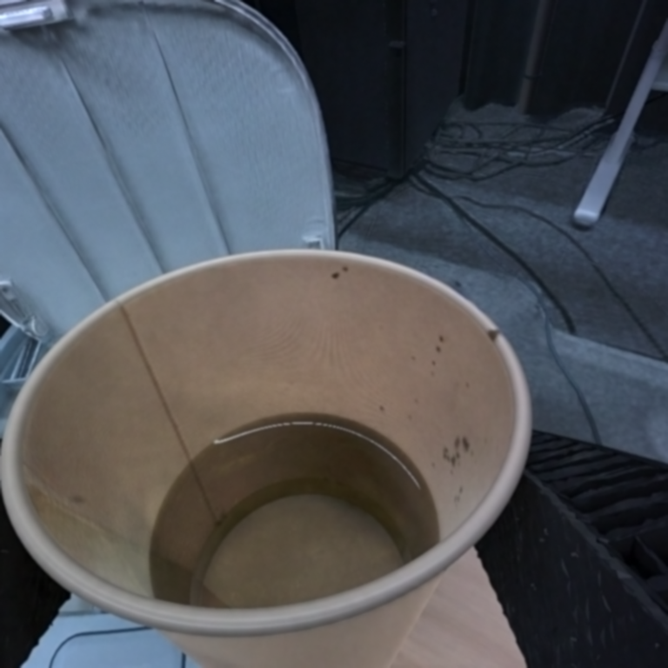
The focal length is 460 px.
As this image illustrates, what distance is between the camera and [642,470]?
0.219 ft

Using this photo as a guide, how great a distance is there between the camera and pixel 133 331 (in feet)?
0.29

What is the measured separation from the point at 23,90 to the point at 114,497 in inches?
6.00

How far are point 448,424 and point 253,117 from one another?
0.14m

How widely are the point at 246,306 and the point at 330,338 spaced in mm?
21

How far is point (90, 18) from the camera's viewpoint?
0.15 metres

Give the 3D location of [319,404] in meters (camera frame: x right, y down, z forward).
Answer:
(-0.004, 0.018, 0.120)

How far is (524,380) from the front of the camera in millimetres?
67

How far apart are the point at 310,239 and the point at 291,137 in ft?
0.14

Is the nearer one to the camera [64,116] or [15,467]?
[15,467]

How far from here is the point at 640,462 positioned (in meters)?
0.07

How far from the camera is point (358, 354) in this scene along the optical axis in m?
0.11

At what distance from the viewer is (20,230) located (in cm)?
19.8

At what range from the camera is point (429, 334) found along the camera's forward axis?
9.3cm

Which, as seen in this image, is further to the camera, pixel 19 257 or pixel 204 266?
pixel 19 257

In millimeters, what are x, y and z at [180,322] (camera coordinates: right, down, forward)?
(-32, -2, 97)

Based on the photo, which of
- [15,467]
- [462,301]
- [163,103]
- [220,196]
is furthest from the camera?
[220,196]
